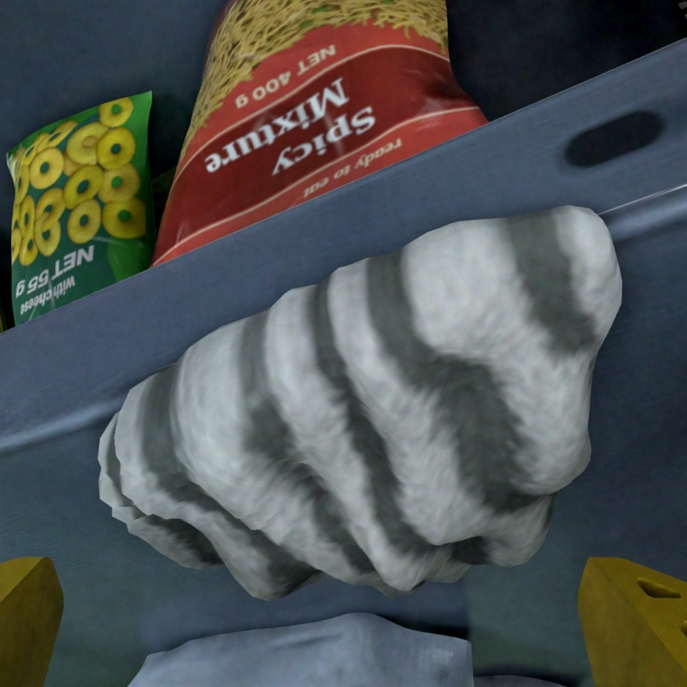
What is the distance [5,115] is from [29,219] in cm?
9.1

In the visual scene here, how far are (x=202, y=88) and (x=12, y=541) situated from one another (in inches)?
12.76

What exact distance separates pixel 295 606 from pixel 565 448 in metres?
0.148

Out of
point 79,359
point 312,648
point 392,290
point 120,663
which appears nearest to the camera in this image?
point 392,290

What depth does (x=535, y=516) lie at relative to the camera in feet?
0.407

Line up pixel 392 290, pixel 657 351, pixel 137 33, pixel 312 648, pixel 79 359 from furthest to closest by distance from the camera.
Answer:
1. pixel 137 33
2. pixel 312 648
3. pixel 79 359
4. pixel 657 351
5. pixel 392 290

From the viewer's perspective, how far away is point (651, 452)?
143 mm

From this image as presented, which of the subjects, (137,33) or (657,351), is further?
(137,33)

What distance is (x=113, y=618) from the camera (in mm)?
235

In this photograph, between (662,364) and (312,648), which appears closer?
(662,364)

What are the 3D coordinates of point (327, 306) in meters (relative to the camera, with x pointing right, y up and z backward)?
(-0.002, 0.005, -0.096)

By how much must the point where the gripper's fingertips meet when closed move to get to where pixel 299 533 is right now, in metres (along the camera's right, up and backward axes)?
(-0.003, 0.011, 0.010)

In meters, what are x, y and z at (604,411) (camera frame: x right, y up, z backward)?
(0.049, -0.013, -0.132)

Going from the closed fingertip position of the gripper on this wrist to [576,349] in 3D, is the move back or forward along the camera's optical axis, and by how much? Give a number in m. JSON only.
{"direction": "back", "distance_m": 0.031}

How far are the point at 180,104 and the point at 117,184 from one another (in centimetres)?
8.6

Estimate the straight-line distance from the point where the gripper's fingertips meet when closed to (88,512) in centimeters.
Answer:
7.2

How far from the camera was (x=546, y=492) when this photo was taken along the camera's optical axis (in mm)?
111

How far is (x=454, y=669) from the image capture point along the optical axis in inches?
8.87

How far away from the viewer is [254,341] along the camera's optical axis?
103 mm

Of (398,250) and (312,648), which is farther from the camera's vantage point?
(312,648)

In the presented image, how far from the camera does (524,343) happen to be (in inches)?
3.66

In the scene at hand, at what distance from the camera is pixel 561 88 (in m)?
0.500

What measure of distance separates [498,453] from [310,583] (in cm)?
6.0

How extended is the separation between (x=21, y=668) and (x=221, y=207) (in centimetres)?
28.1

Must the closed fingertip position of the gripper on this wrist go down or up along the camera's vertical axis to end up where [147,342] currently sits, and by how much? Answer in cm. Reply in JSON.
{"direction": "up", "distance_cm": 4.2}

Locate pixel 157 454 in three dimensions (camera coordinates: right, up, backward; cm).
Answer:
(-3.0, -1.8, -11.2)

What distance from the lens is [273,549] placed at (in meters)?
0.120
